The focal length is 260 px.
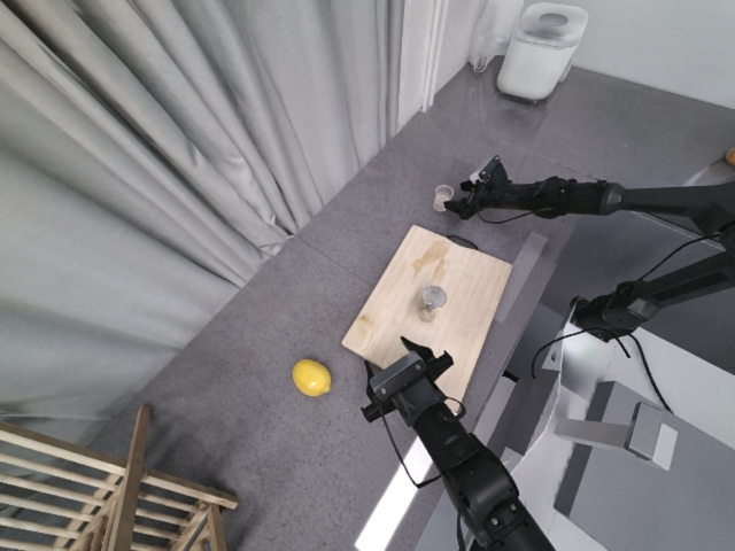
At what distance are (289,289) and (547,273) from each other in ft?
2.155

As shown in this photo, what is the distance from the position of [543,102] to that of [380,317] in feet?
3.276

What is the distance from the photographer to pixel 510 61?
87.4cm

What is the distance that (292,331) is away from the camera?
62.8 cm

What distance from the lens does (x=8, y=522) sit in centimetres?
33.8

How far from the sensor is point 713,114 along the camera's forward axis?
862mm

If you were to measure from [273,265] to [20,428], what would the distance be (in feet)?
1.573

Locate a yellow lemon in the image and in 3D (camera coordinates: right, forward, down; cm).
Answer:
(303, 377), at (-12.8, 52.2, 20.5)

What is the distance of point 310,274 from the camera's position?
2.266ft

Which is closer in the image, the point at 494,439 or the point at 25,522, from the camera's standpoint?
the point at 25,522

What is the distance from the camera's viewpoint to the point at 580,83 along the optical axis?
3.191 feet

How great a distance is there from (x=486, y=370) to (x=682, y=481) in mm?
400

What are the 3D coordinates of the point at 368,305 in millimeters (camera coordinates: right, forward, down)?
(1, 624, 73)

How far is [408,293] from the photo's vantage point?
0.632 meters

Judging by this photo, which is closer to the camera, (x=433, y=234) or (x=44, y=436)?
(x=44, y=436)

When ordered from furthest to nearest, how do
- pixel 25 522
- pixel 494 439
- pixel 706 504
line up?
pixel 494 439, pixel 706 504, pixel 25 522

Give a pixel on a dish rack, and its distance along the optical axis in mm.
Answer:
(117, 524), 311 mm

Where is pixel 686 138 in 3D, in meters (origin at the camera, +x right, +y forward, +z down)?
(1.012, 0.823, -0.436)

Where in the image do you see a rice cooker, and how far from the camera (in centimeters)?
(533, 78), 87.5 centimeters

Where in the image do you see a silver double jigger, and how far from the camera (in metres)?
[431, 300], 0.550 metres

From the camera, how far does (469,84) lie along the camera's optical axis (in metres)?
1.009
